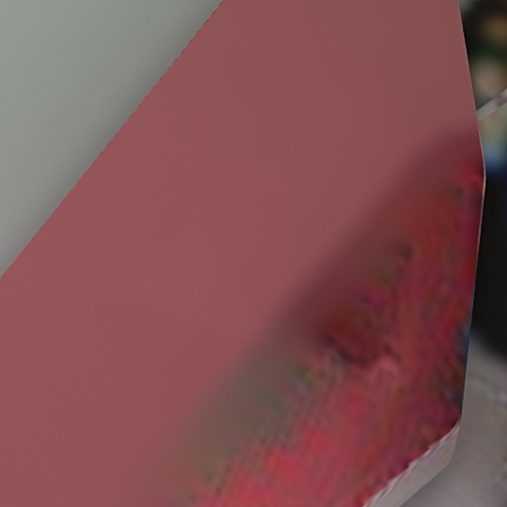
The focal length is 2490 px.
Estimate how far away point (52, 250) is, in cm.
69.4
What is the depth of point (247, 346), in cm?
67.4
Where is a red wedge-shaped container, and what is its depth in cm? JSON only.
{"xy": [143, 385], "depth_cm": 67.1}
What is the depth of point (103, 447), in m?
0.663
